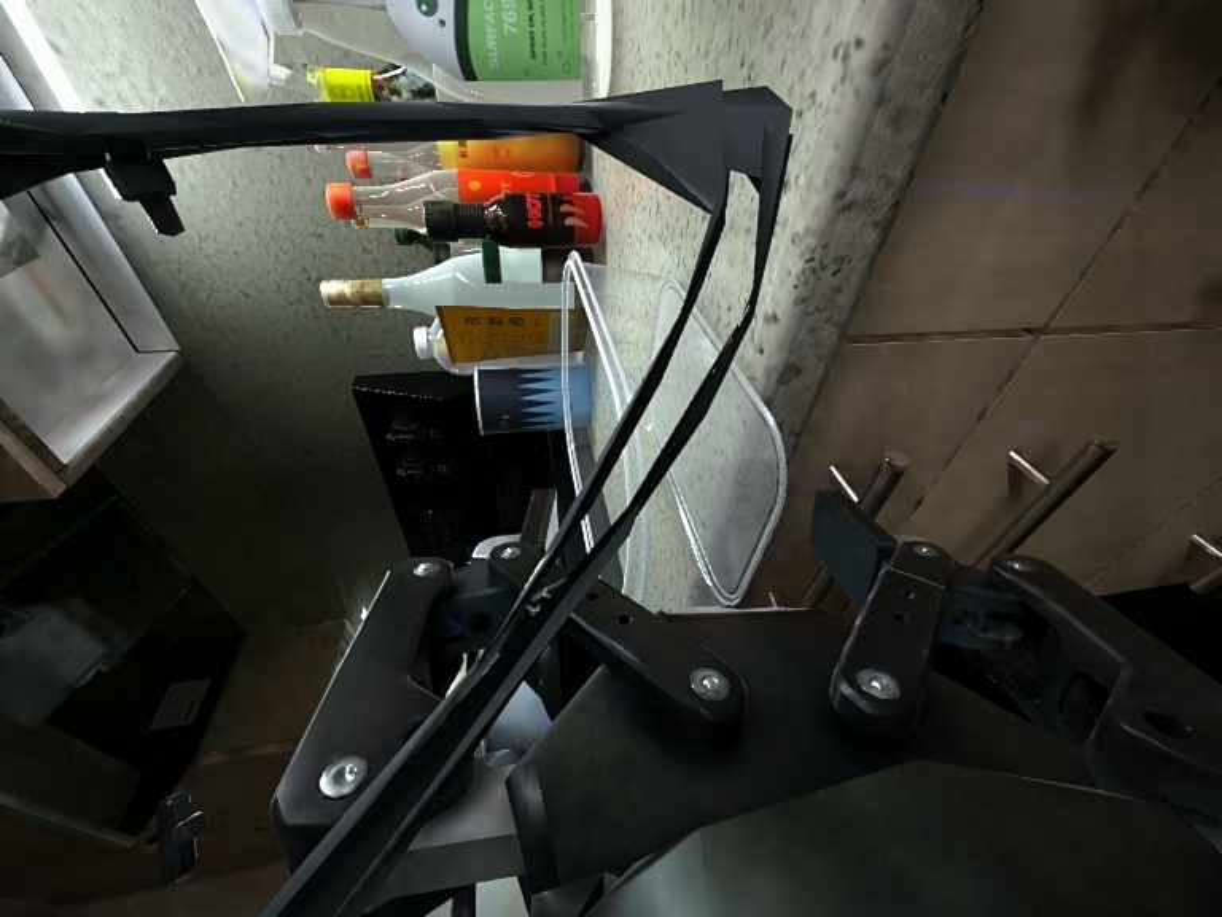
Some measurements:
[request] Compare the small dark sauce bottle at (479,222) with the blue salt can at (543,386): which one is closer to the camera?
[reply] The small dark sauce bottle.
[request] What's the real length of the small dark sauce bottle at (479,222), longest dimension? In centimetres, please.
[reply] 13.2 centimetres.
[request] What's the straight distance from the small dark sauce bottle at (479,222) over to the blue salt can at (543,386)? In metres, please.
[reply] 0.200 metres.
